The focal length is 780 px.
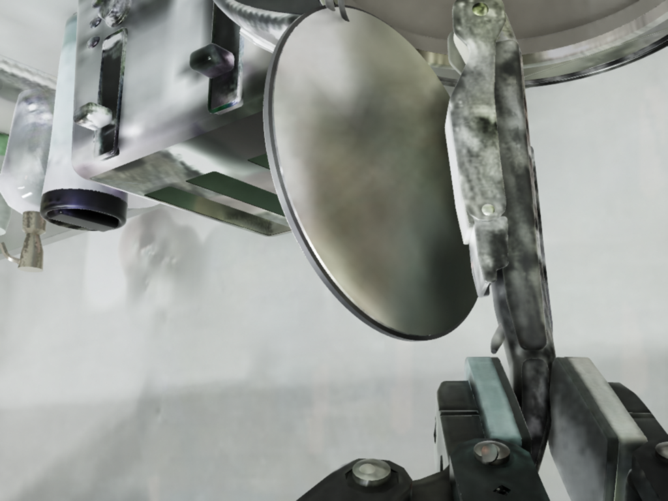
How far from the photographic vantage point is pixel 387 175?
0.23 meters

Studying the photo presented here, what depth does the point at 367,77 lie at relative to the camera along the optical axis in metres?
0.24

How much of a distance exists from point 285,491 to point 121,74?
0.38 meters

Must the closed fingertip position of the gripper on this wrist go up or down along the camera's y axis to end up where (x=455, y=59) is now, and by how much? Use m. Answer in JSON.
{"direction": "up", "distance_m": 0.079}

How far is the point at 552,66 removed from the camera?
574mm

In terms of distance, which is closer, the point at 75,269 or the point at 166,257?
the point at 166,257

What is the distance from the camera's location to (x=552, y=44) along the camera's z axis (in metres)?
0.27

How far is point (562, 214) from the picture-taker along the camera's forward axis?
1.848ft

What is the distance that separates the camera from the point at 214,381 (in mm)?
779

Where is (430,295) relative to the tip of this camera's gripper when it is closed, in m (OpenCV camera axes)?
(-0.010, -0.017, 0.070)

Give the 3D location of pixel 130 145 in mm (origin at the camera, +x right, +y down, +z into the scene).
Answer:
(-138, -71, 529)

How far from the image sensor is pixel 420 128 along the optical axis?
0.25 metres

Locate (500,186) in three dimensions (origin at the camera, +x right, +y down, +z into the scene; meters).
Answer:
(0.036, -0.014, 0.171)

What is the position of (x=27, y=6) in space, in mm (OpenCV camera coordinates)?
(-267, -213, 683)

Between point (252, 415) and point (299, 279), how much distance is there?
0.443 ft

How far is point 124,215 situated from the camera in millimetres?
666

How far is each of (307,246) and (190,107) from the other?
12.39 inches

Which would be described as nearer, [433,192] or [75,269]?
[433,192]

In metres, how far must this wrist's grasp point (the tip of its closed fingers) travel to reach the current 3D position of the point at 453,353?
0.44

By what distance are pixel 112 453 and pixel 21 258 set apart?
237mm

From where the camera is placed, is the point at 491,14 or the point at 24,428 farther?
the point at 24,428

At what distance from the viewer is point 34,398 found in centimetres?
100.6

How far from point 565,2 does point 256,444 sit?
543 millimetres

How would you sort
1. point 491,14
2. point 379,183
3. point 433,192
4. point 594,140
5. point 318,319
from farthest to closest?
point 318,319
point 594,140
point 433,192
point 379,183
point 491,14

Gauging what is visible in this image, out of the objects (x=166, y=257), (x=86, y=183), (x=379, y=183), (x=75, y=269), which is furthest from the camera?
(x=75, y=269)

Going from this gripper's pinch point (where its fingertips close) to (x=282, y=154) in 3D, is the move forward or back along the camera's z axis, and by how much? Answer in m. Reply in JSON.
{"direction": "forward", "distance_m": 0.036}

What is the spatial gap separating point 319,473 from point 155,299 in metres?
0.31
